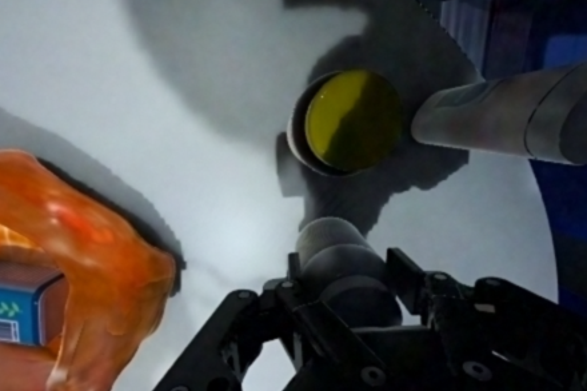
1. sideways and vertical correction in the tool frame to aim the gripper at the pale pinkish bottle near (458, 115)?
Move 6.6 cm right and 8.6 cm up.
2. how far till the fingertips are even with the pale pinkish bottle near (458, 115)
Around 1.5 cm forward.
